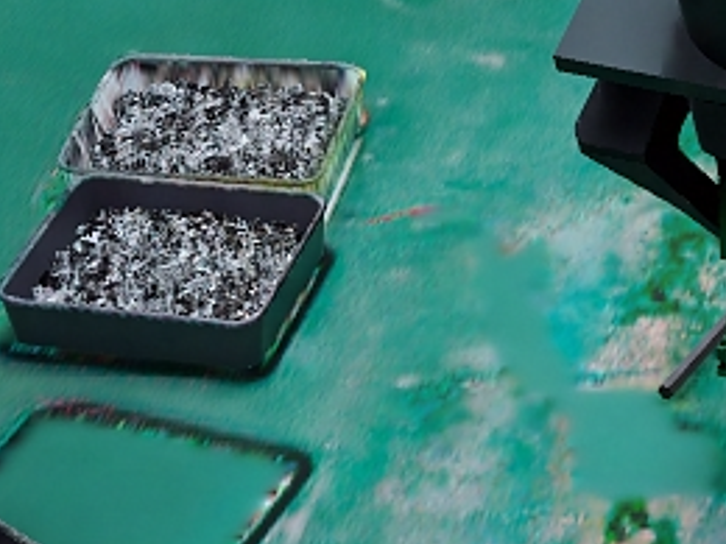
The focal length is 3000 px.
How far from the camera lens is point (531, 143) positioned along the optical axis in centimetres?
103.2

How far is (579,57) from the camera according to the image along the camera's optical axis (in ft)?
2.328

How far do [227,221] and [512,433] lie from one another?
0.146 metres

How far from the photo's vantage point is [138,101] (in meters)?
1.056

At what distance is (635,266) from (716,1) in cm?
29.4

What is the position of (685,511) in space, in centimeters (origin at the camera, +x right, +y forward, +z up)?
(9.2, 85.8, -6.9)

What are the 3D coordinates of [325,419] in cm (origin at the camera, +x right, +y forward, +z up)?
(-1.1, 91.1, -4.5)

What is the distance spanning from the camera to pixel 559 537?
0.854 m

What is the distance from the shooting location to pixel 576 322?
94.1 centimetres

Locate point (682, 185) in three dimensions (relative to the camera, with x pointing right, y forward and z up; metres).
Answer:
(0.080, 0.750, 0.022)

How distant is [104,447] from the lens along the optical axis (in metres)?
0.910

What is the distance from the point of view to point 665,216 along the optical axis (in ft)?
3.237

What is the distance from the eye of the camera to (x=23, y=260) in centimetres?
96.3

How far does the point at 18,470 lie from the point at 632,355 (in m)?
0.189

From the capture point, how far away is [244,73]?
1.057m
